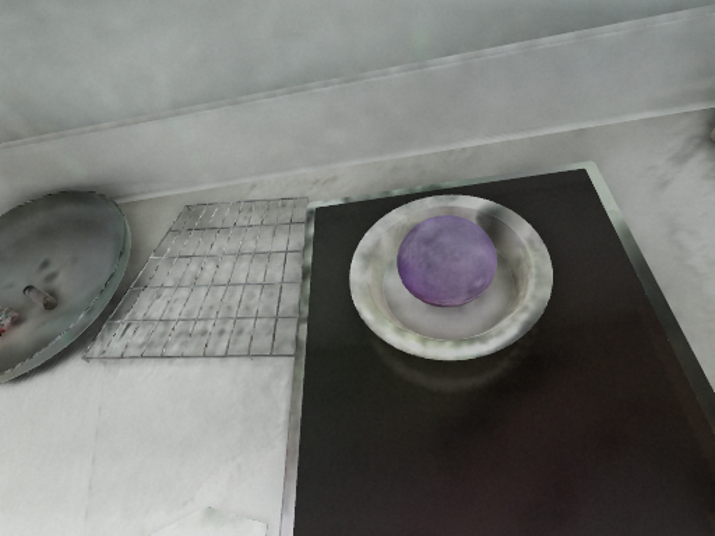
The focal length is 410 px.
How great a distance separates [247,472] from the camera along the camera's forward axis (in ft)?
1.040

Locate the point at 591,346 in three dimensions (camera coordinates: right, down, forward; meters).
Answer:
(0.180, 0.061, 0.316)

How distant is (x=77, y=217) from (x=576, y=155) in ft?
1.964

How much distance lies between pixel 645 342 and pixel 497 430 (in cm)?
13.2

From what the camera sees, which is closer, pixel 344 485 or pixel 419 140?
pixel 344 485

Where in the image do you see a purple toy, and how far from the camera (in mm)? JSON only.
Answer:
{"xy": [465, 251], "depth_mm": 310}

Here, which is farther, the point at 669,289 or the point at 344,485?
the point at 669,289

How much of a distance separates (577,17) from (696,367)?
1.034ft

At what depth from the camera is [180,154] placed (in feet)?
1.582

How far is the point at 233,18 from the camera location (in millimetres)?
374

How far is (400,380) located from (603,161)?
1.021 ft

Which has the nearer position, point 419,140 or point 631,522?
point 631,522

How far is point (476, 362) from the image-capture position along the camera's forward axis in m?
0.326

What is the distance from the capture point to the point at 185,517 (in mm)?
306

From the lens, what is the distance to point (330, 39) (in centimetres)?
39.0

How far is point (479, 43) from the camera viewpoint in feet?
1.298

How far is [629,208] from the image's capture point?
38.5cm

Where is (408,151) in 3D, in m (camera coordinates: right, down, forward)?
(0.060, -0.137, 0.483)
